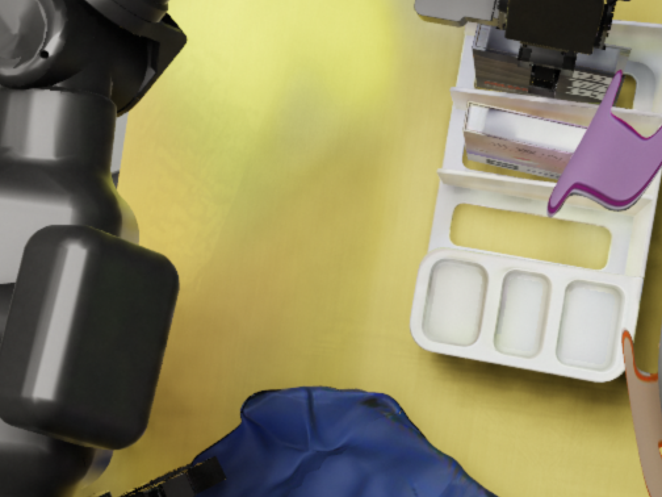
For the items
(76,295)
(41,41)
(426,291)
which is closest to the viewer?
(76,295)

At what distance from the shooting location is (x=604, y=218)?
2117 millimetres

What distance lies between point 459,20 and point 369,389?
0.54 m

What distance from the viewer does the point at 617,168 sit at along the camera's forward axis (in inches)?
65.13

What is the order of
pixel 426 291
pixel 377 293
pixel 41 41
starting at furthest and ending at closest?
1. pixel 377 293
2. pixel 426 291
3. pixel 41 41

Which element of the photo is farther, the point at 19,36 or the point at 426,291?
the point at 426,291

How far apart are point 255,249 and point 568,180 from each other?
26.06 inches

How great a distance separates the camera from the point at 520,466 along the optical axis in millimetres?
2110

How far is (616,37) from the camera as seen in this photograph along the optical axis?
6.659 ft

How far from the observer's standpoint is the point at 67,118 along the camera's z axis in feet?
4.85

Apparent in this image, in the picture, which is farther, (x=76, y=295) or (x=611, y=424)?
(x=611, y=424)

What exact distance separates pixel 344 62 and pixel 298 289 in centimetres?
26.2

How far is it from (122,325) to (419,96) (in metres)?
0.86

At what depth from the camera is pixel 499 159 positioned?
2074mm

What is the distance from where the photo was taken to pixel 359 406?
205.3cm

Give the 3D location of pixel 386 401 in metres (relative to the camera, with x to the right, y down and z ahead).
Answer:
(0.060, 0.165, 2.062)

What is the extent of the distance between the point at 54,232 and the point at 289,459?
0.73 meters

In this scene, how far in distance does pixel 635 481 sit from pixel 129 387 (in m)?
0.89

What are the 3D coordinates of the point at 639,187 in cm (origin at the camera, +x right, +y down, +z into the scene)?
(27.9, -5.5, 173.9)

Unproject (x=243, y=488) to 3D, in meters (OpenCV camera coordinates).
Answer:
(-0.093, 0.255, 2.035)

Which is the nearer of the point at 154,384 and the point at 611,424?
the point at 154,384

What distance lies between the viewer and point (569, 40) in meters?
1.61

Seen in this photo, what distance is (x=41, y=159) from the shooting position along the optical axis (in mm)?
1470
